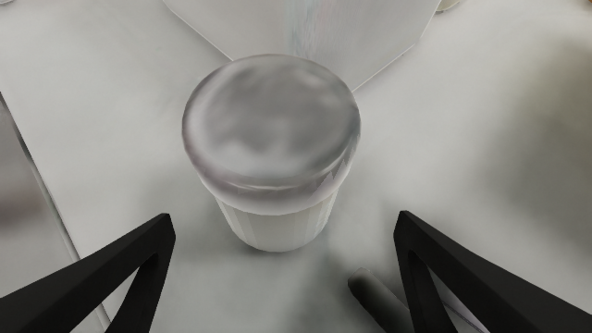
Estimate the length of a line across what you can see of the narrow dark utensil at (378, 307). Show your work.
Actual size ≈ 1.4 cm
Edge pixels: (370, 315), (393, 294)
Apparent size = √((393 − 370)² + (315 − 294)²) = 31 px
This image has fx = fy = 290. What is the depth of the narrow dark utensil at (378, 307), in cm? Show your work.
Depth = focal length × actual size / apparent size = 290 × 1.4 / 31 = 13.1 cm
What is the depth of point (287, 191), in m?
0.083
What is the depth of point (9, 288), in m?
0.142
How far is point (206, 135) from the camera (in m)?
0.092
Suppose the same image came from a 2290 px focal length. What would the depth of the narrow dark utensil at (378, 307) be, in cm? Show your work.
Depth = focal length × actual size / apparent size = 2290 × 1.4 / 31 = 103.4 cm
